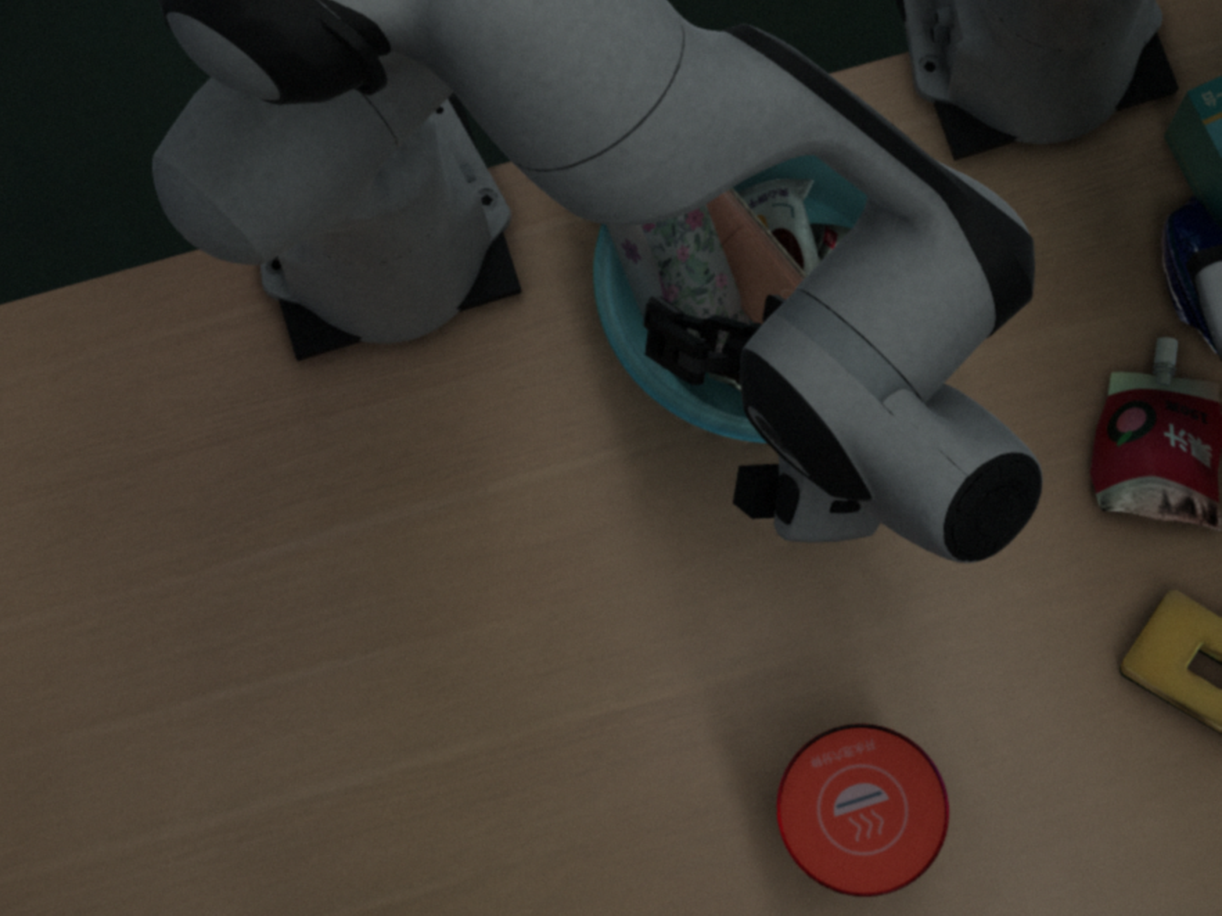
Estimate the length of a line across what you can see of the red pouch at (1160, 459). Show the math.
Physical size ≈ 11.1 cm
Endpoints: (1152, 518), (1174, 367)
Size in the image = √((1174 − 1152)² + (518 − 367)²) = 153 px
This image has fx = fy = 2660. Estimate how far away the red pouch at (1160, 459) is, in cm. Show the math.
Depth = focal length × physical size / size in the image = 2660 × 11.1 / 153 = 193.0 cm
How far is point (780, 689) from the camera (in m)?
1.855
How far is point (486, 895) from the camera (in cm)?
183.1
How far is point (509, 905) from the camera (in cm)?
182.8
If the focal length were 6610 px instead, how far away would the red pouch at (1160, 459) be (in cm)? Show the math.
Depth = focal length × physical size / size in the image = 6610 × 11.1 / 153 = 479.5 cm
